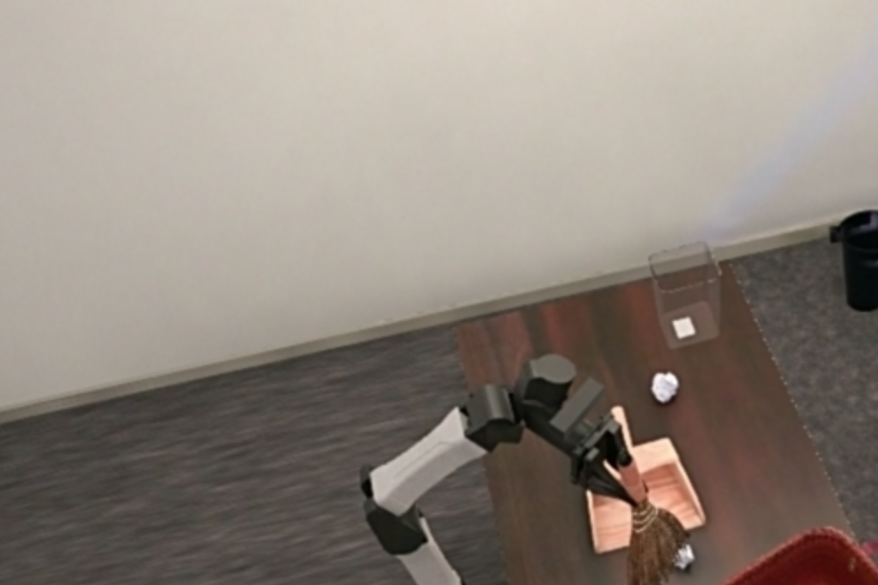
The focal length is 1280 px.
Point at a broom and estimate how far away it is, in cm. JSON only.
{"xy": [649, 529], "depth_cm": 187.1}
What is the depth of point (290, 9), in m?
2.949
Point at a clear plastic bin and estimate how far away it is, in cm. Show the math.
Position in the image: (697, 279)
Edges: (681, 246), (697, 343)
Size in the image = √((697 - 681)² + (343 - 246)²) = 98 px
True size ≈ 19.5 cm
Depth = focal length × true size / size in the image = 1280 × 19.5 / 98 = 254.7 cm
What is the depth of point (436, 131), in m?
3.261
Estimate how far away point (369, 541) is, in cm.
330.8
